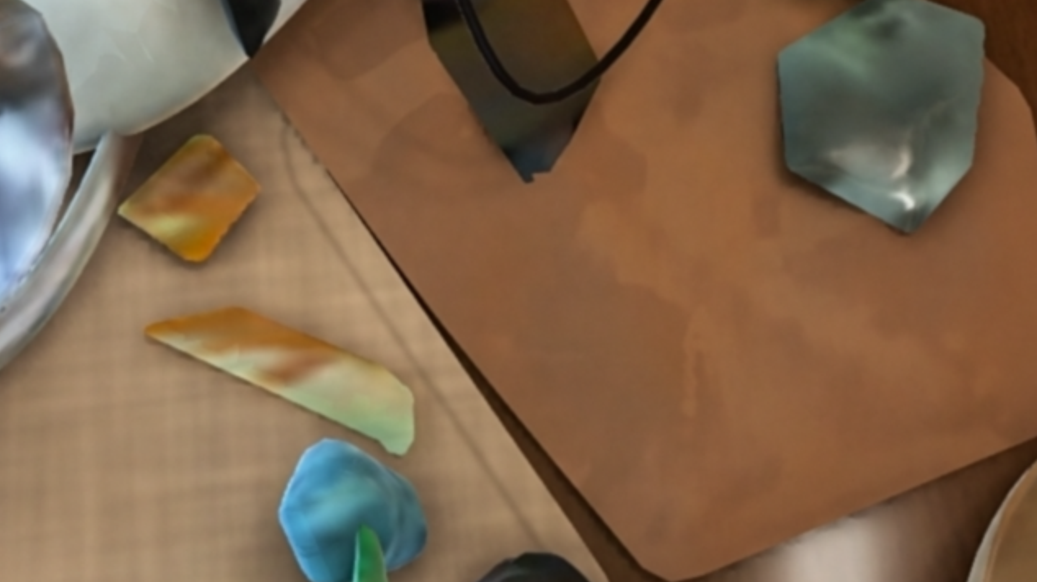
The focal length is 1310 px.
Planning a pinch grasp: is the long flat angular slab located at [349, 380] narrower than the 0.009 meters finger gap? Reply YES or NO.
NO
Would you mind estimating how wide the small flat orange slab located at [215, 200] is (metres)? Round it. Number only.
0.03
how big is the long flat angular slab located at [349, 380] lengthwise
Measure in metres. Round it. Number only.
0.08
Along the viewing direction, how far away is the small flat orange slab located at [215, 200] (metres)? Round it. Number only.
0.41
